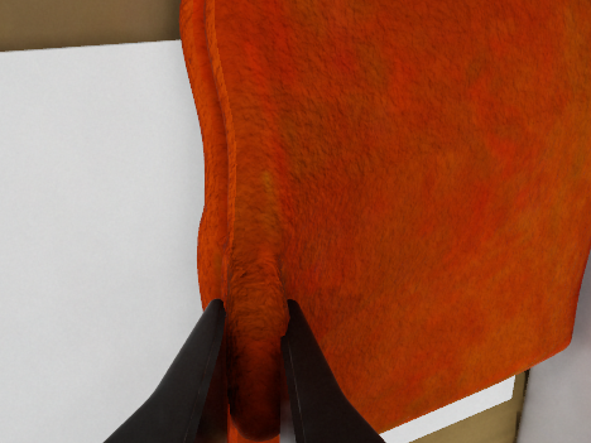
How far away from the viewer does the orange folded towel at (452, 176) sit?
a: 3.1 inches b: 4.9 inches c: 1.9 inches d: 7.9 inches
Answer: b: 4.9 inches
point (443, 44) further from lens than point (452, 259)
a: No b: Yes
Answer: a: No
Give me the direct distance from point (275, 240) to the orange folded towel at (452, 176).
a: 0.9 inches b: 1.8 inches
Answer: b: 1.8 inches
